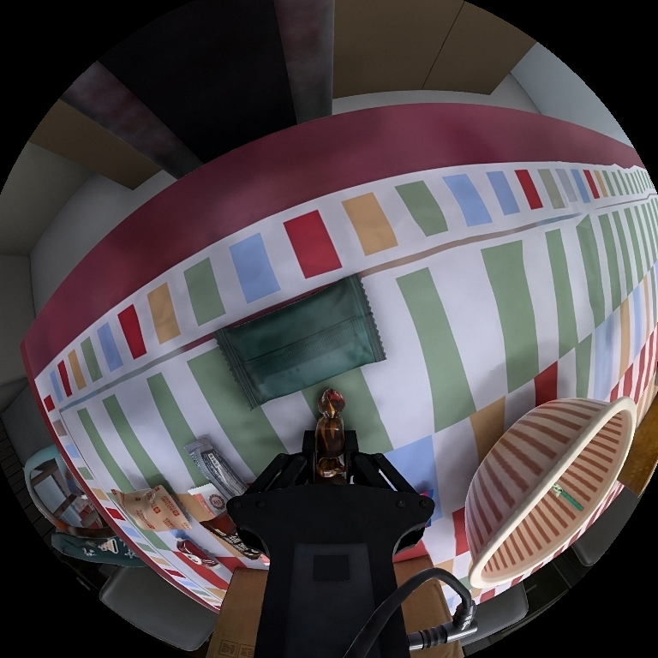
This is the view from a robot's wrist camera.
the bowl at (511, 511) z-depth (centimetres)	8
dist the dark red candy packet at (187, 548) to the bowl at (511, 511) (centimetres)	31
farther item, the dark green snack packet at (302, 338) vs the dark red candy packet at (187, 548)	dark red candy packet
